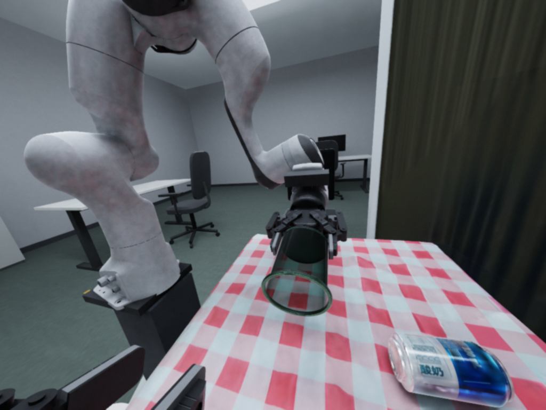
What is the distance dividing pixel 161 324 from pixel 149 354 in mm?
136

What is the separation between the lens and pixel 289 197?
5.760 ft

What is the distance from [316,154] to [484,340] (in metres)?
0.444

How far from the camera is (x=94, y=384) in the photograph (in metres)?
0.095

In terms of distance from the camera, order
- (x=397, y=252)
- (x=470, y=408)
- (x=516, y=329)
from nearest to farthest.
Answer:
(x=470, y=408)
(x=516, y=329)
(x=397, y=252)

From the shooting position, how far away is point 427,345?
24.1 centimetres

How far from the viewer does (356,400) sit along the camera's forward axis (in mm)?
244

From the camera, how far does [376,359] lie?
0.282 m

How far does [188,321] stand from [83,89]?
1.970ft

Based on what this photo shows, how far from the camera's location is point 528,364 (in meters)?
0.263

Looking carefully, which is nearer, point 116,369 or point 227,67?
point 116,369

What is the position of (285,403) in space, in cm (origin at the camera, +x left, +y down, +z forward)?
(-1.7, 27.1, 24.5)

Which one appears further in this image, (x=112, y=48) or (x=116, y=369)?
(x=112, y=48)

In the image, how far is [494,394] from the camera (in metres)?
0.207

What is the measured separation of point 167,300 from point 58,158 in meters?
0.375

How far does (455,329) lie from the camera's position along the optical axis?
1.048ft

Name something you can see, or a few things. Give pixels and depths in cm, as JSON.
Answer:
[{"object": "dark cylindrical container", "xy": [305, 296], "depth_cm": 26.7}]

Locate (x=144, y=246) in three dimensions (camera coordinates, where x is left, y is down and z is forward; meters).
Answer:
(0.307, 0.100, 0.430)
